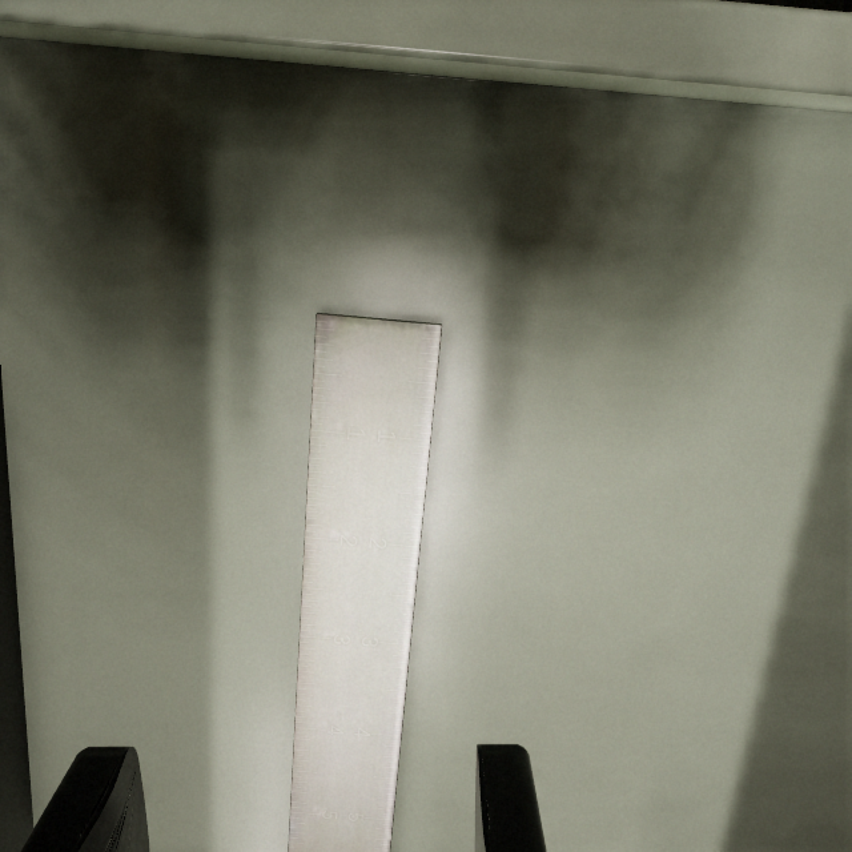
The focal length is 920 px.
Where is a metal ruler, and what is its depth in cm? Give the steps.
Position in the image: (357, 400)
Opposite edges: (302, 582), (416, 588)
Size in pixels = √((416 - 302)² + (588 - 582)²) = 114 px
Real size ≈ 2.6 cm
Depth = focal length × real size / size in pixels = 920 × 2.6 / 114 = 21.0 cm
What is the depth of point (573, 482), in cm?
20.2
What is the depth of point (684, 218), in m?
0.183
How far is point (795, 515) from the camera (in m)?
0.205
